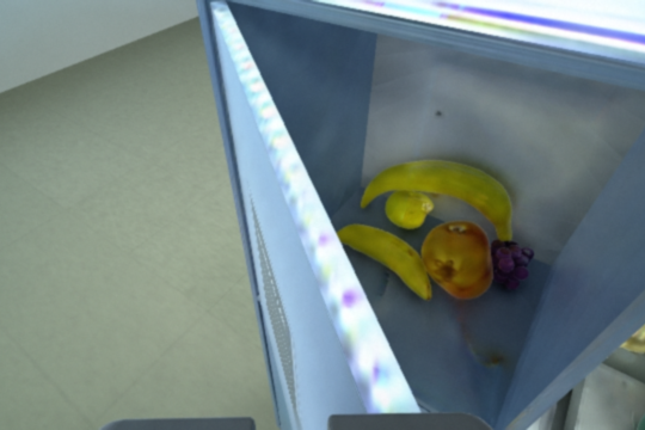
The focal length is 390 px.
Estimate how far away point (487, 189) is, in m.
0.430
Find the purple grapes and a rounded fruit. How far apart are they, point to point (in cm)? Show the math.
Purple grapes: pixel (507, 253), depth ≈ 42.7 cm
Rounded fruit: pixel (460, 245), depth ≈ 39.7 cm
Offset across the image ≈ 6.4 cm
Depth offset = 42.7 - 39.7 = 3.0 cm
Straight-line distance = sqrt(offset across the image^2 + depth offset^2) = sqrt(6.4^2 + 3.0^2) = 7.1 cm
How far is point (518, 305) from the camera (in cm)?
43.5
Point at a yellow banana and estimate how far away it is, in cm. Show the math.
Position in the image: (407, 178)
Edge pixels: (375, 176), (512, 209)
Span in the image = sqrt((512 - 375)^2 + (209 - 176)^2) = 141 px
Actual span ≈ 16.1 cm
Distance from the camera = focal length * actual span / span in the image = 390 * 16.1 / 141 = 44.5 cm
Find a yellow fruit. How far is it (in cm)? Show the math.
Position in the image: (361, 239)
Edge pixels: (348, 225), (429, 281)
Span in the image = sqrt((429 - 348)^2 + (281 - 225)^2) = 98 px
Actual span ≈ 11.5 cm
Distance from the camera = focal length * actual span / span in the image = 390 * 11.5 / 98 = 45.8 cm
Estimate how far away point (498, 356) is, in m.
0.393
